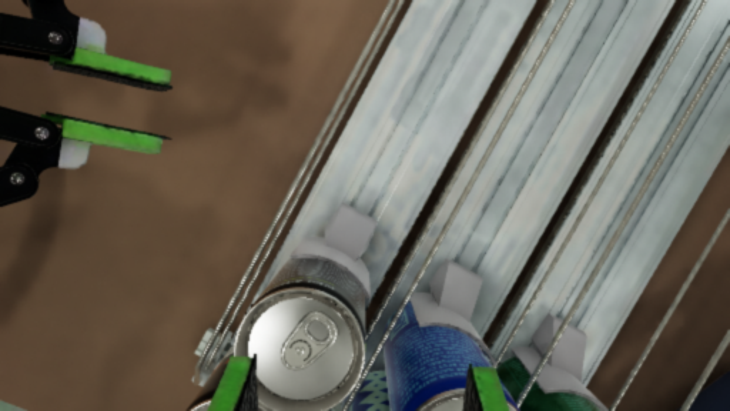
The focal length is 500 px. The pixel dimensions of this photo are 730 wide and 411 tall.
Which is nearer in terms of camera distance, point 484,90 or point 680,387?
point 484,90

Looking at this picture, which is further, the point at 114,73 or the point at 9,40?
the point at 114,73

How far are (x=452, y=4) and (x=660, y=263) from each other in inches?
8.39

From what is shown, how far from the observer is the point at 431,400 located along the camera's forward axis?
0.611 ft

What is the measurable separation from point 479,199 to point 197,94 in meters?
0.189

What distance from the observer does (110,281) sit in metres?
0.329

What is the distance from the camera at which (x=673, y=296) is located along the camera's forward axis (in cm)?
33.1

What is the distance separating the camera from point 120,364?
1.092ft

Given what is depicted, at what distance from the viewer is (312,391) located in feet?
0.674

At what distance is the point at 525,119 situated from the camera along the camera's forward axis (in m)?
0.311

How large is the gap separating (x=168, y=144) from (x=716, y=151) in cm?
34.3

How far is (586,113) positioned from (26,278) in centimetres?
37.2

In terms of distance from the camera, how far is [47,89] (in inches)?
12.54

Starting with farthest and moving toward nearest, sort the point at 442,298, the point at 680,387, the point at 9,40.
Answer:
the point at 680,387 → the point at 442,298 → the point at 9,40

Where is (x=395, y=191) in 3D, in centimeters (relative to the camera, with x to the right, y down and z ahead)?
(1.9, -0.8, 31.5)

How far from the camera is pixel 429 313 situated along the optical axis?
0.273 metres

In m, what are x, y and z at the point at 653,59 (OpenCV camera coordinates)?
(0.178, -0.090, 0.312)

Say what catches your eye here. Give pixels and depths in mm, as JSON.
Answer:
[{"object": "white beverage can dispenser", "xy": [542, 110], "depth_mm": 311}]
